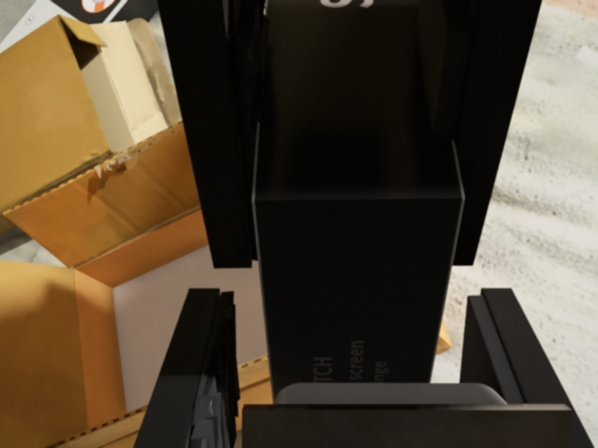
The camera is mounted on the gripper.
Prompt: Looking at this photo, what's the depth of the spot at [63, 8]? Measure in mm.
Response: 646 mm.

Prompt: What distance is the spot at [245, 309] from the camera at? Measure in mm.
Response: 471 mm.

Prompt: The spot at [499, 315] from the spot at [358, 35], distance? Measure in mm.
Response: 62 mm.

